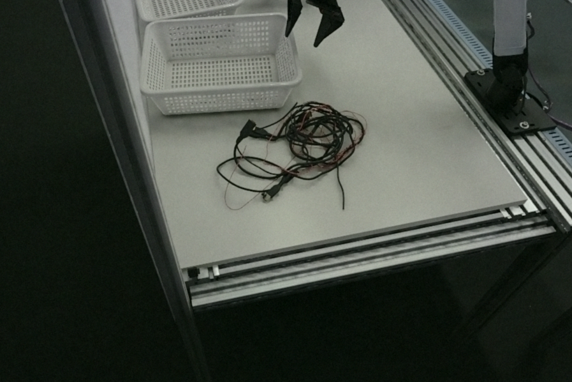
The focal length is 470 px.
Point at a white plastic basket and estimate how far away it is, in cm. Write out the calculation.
Pixel: (277, 89)
Edge pixels: (140, 69), (298, 58)
Apparent span = √((298 − 140)² + (69 − 58)²) = 158 px
True span ≈ 35.6 cm
Distance from the camera = focal length × true span / apparent span = 470 × 35.6 / 158 = 105.9 cm
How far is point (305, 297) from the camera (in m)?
1.588
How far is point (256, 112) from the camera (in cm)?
109.7
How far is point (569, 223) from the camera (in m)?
0.869
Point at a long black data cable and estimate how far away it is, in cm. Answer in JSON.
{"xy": [266, 197], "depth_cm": 92.9}
